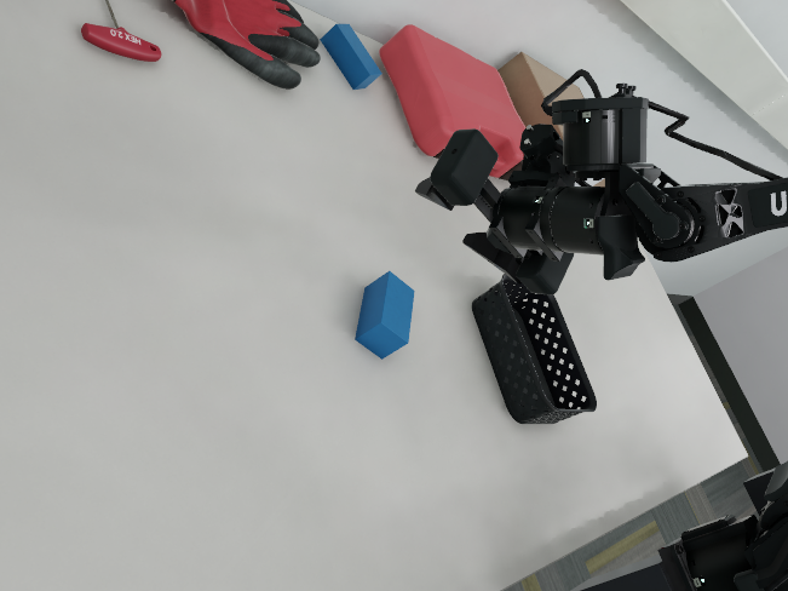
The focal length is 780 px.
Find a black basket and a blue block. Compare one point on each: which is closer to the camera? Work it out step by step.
Black basket: at (521, 388), depth ≈ 96.2 cm
Blue block: at (381, 298), depth ≈ 82.1 cm
Comparison: 82.1 < 96.2
Closer to the camera: blue block
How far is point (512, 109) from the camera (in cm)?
133.7
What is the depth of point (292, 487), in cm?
65.0
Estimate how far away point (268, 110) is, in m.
0.89
